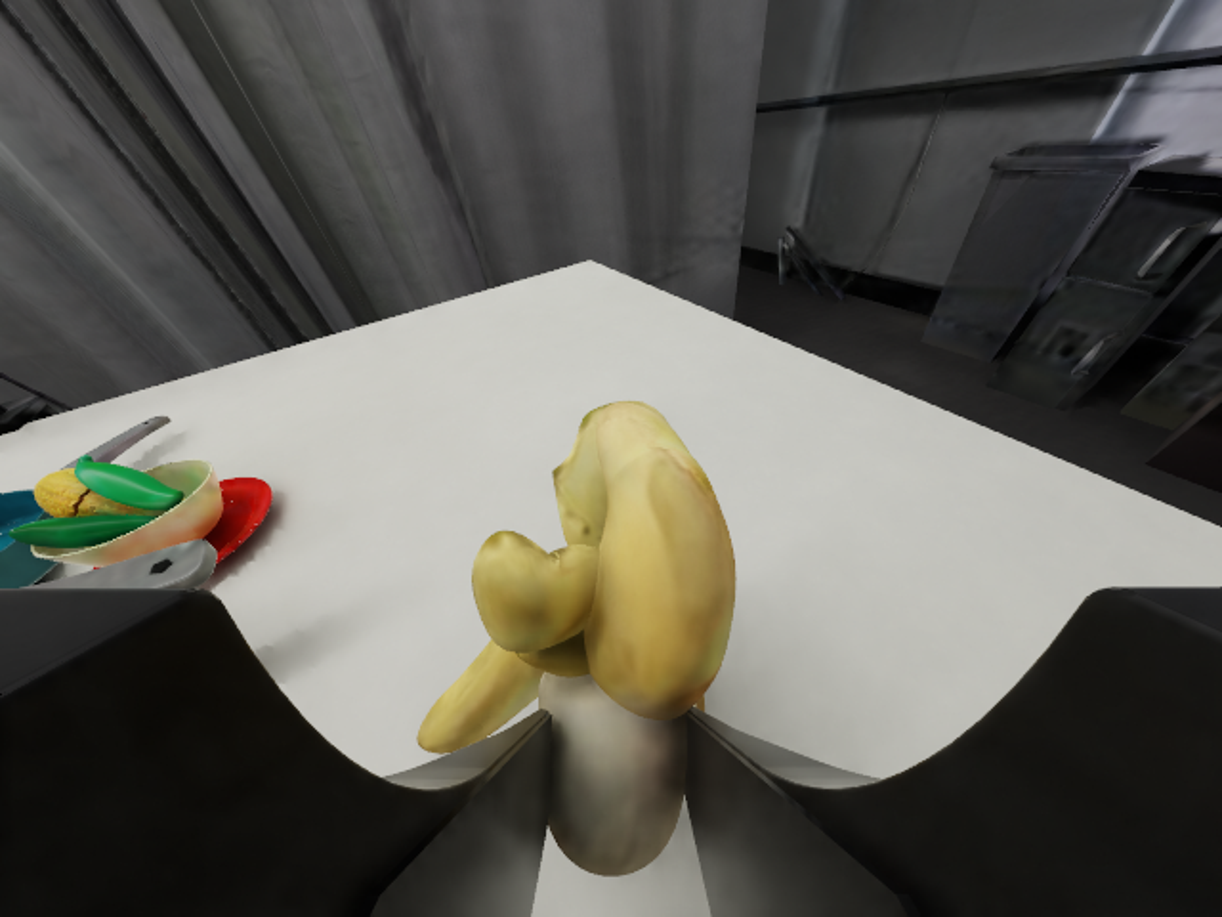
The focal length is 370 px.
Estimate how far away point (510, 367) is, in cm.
38.7
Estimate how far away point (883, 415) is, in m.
0.28
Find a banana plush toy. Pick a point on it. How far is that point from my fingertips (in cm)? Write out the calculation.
Where the fingertips would meet: at (614, 713), depth ≈ 10.9 cm
Banana plush toy: at (632, 490), depth ≈ 9.2 cm
Forward = object depth - fingertip depth = 9.2 - 10.9 = -1.7 cm
Right of the fingertips ≈ 0.5 cm
Down from the fingertips ≈ -6.8 cm
Total distance = √(forward² + right² + down²) = √((-1.7)² + 0.5² + (-6.8)²) = 7.0 cm
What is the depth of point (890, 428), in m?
0.26
